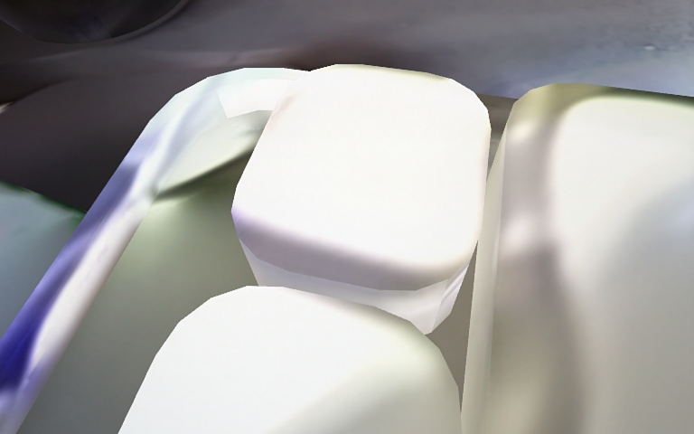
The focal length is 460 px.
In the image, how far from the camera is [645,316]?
0.302 ft

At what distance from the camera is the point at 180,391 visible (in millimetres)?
87

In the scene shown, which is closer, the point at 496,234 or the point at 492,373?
the point at 492,373

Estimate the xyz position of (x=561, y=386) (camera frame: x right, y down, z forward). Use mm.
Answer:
(40, 31, 85)

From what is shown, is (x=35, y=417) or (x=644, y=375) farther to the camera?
(x=35, y=417)

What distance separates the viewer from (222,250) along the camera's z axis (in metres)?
0.14

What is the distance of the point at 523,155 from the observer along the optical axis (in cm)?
11.7

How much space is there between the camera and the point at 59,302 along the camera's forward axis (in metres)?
0.12

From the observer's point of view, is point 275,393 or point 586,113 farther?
point 586,113

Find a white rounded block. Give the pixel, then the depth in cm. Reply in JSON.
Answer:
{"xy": [398, 171], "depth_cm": 11.6}

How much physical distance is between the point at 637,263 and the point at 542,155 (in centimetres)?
3.4

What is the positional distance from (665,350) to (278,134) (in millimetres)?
100

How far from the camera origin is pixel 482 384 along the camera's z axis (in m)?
0.09

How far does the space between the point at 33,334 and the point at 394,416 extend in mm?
95

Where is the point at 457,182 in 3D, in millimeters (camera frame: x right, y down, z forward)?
(27, -9, 113)

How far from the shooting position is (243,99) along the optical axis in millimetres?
173

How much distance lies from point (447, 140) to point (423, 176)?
0.01 metres

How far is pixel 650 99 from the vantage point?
12.8cm
